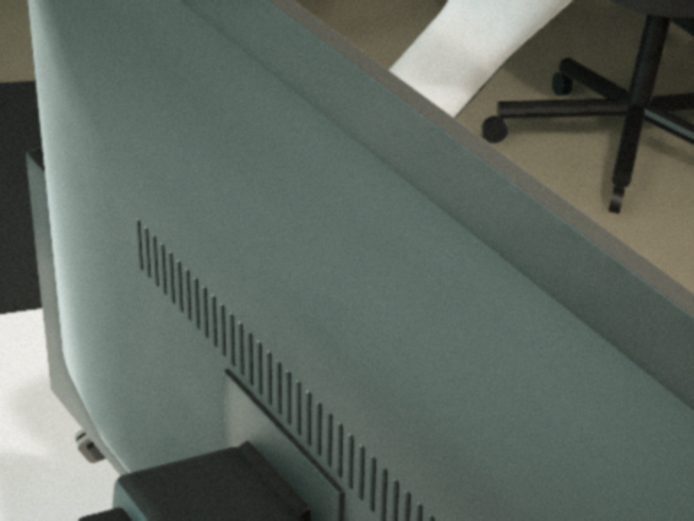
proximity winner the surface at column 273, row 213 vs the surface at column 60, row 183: The surface at column 273, row 213.
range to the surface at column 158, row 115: 88.0 centimeters.
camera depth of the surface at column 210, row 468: 85.4 centimeters.
